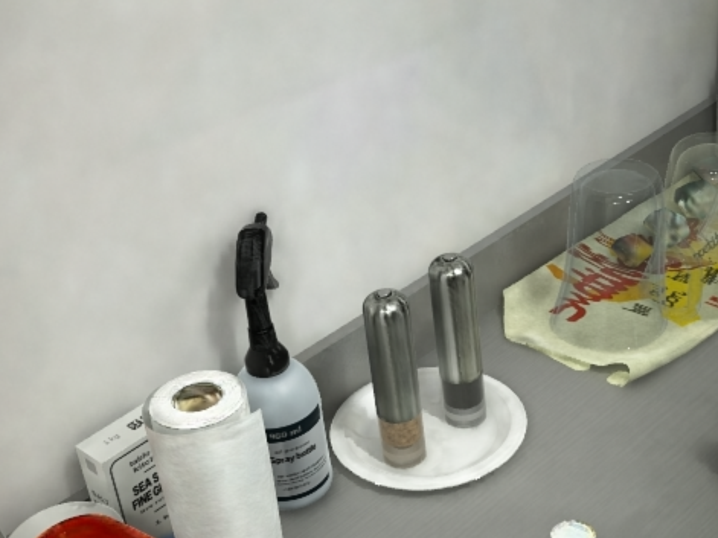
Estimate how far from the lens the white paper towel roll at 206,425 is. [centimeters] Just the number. 103.8
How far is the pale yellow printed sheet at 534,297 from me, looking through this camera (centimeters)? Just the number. 162.0
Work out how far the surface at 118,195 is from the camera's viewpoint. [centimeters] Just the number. 117.1
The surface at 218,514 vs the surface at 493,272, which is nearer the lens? surface at 218,514
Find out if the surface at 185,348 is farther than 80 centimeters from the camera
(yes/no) Yes.
